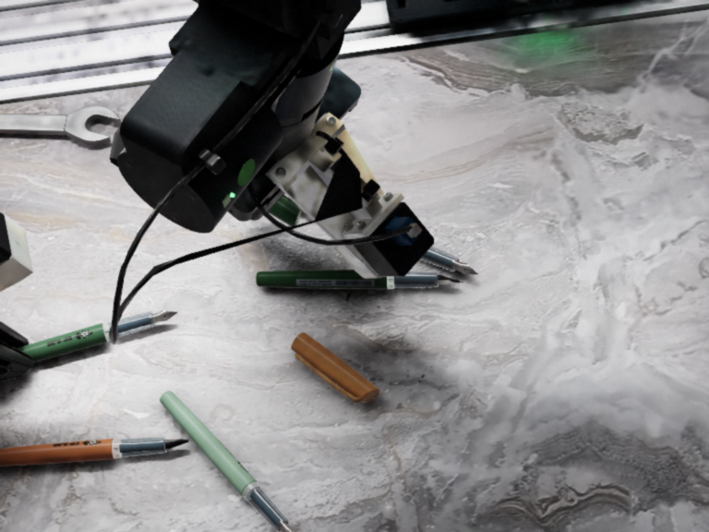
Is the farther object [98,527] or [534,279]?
[534,279]

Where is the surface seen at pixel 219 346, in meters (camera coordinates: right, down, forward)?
(-0.080, 0.048, 0.955)

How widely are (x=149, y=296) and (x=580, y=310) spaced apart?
0.851 feet

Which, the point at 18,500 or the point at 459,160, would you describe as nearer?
the point at 18,500

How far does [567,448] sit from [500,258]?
130mm

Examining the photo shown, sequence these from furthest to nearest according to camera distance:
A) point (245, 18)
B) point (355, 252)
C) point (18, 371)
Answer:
1. point (18, 371)
2. point (355, 252)
3. point (245, 18)

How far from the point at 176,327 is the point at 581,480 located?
0.841ft

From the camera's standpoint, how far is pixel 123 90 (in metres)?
1.059

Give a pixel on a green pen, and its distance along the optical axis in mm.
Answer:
(240, 481), 898 mm

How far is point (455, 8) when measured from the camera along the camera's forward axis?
41.44 inches

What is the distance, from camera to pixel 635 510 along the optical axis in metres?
0.882

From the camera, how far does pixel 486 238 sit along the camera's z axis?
978 mm

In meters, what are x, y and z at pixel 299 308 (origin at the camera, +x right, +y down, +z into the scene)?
(-0.033, 0.026, 0.964)

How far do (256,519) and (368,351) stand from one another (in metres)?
0.121

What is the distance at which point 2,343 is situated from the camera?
0.927m

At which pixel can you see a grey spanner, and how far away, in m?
(78, 125), 1.039 m

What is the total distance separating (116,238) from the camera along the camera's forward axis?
1.000 metres

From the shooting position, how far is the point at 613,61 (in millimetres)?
1039

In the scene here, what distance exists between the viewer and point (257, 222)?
99.8 cm

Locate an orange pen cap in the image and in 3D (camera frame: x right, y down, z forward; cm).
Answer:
(325, 368), at (-1.7, 5.9, 92.9)
